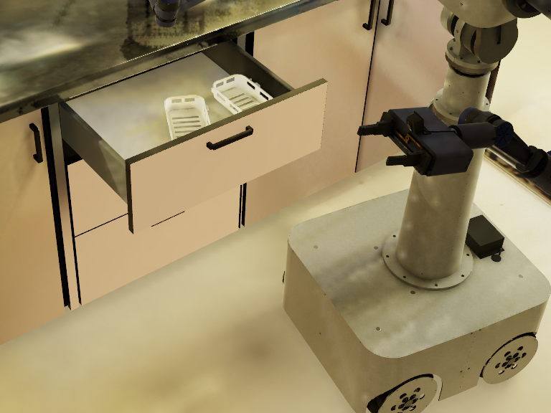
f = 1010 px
Q: the depth at the white drawer tray at (229,91) in cm? Number only.
A: 275
Q: the depth at the spot at (483,243) in cm? Number only.
A: 279
Q: the depth at the spot at (164,138) in cm? Number only.
A: 259
Q: the depth at the spot at (204,229) in cm? Number only.
A: 308
Q: the depth at the spot at (478,296) in cm? Number only.
A: 269
Q: the depth at the spot at (479,262) in cm? Number only.
A: 279
Q: Say the depth of the spot at (417,180). [cm] Number only.
A: 257
